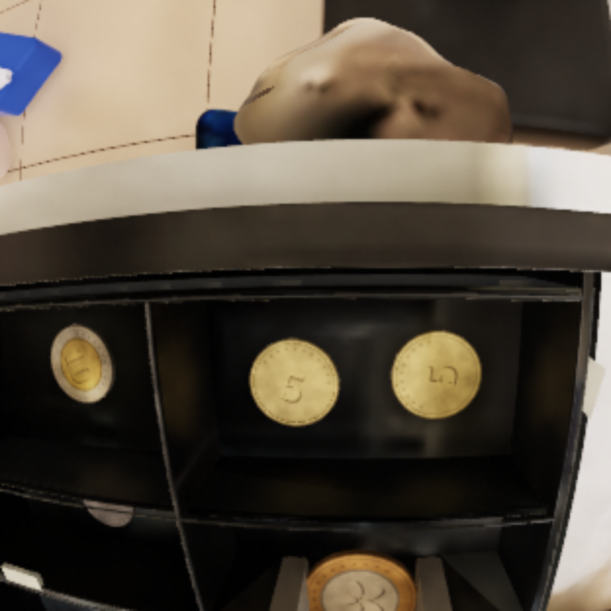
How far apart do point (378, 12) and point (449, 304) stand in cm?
78.1

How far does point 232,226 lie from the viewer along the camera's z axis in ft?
0.297

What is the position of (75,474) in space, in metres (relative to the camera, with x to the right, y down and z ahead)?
(-0.074, 0.051, 0.126)

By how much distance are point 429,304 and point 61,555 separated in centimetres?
15.9

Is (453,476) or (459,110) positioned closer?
(453,476)

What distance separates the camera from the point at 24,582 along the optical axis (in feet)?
0.393

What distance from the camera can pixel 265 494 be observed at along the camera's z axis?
116 millimetres

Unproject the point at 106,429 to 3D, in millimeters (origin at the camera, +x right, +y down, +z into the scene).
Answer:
(-71, 42, 148)

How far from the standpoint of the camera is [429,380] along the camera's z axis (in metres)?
0.128

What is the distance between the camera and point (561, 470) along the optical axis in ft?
0.302

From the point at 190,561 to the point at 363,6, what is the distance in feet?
2.810

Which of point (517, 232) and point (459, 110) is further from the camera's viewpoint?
point (459, 110)

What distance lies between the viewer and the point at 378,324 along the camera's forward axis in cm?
13.0

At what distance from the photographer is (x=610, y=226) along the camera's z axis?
8.0 centimetres

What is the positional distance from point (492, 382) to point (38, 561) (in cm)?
17.3

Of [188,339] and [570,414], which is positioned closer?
[570,414]

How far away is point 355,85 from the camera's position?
185mm
